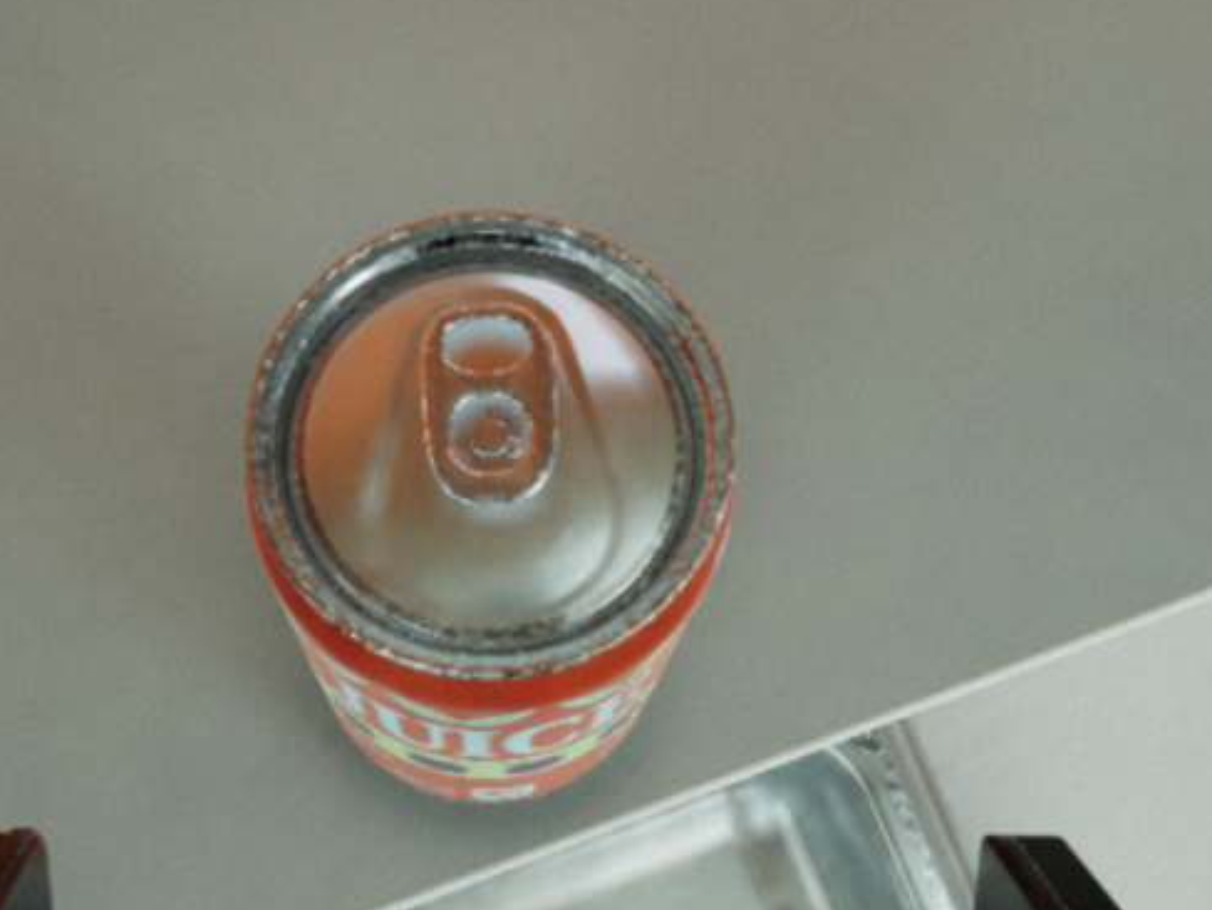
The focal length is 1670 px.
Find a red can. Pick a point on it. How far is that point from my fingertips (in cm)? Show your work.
Where the fingertips would meet: at (509, 865), depth ~ 16.9 cm
Red can: at (548, 559), depth ~ 18.1 cm
Forward = object depth - fingertip depth = 18.1 - 16.9 = 1.2 cm
Right of the fingertips ~ 0.5 cm
Down from the fingertips ~ -3.1 cm
Distance = sqrt(forward**2 + right**2 + down**2) = sqrt(1.2**2 + 0.5**2 + (-3.1)**2) = 3.4 cm
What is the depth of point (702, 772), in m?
0.278
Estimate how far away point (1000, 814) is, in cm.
78.3
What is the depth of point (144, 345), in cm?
29.7
